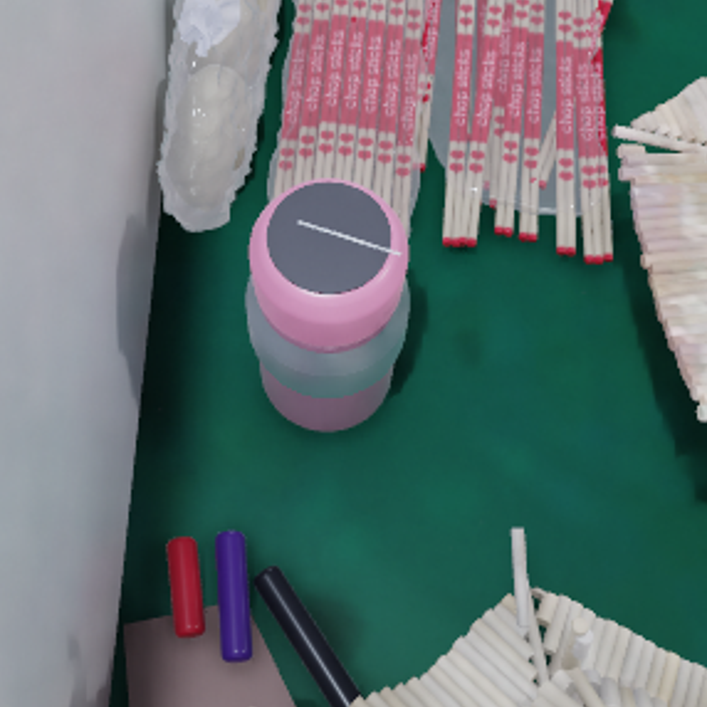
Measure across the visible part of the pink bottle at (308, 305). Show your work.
True span: about 7.0 cm
Opposite edges: (245, 305), (409, 305)
Apparent span = 409 - 245 = 164 px
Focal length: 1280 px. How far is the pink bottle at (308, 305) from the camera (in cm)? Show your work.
Distance from the camera = focal length * true span / apparent span = 1280 * 7.0 / 164 = 54.6 cm
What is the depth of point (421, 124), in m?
0.693
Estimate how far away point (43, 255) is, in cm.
40.8
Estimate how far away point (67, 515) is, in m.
0.460
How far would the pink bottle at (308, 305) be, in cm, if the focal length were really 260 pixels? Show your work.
Distance from the camera = focal length * true span / apparent span = 260 * 7.0 / 164 = 11.1 cm
